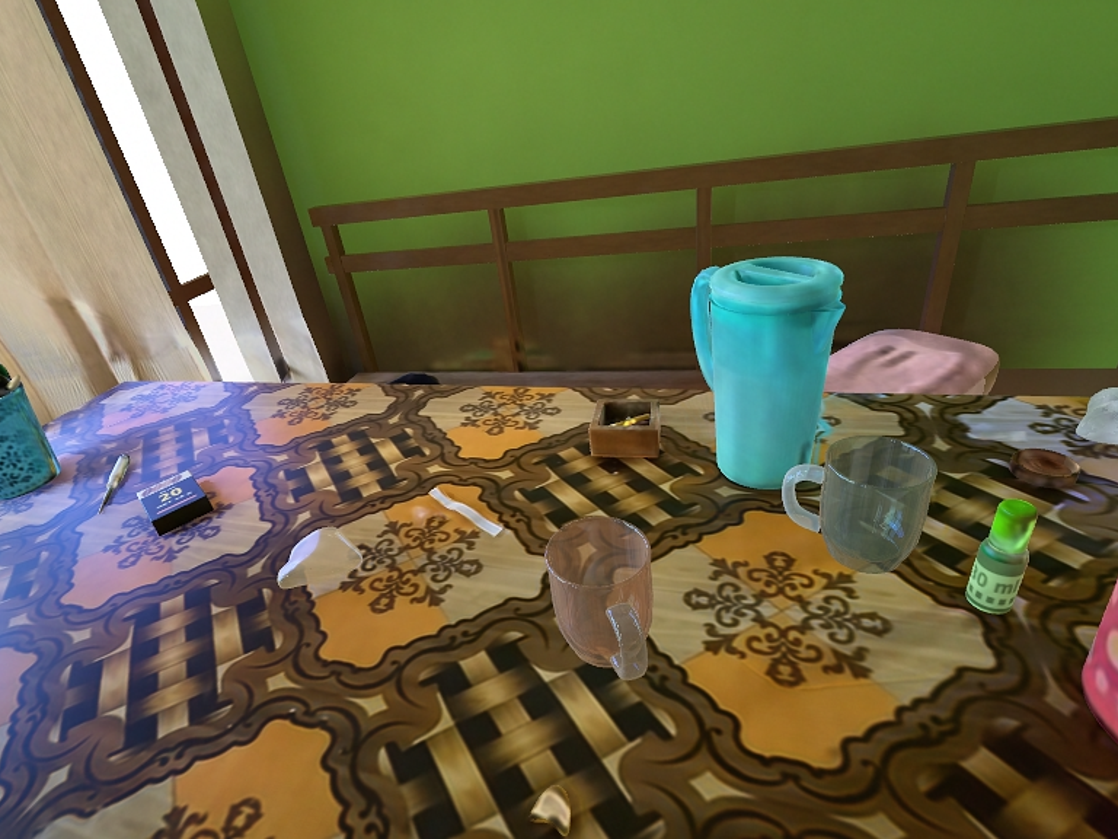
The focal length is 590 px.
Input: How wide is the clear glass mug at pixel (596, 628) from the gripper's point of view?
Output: 7.2 cm
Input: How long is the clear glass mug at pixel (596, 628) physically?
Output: 10.9 cm
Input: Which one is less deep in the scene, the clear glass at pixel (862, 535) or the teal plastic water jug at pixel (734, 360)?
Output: the clear glass
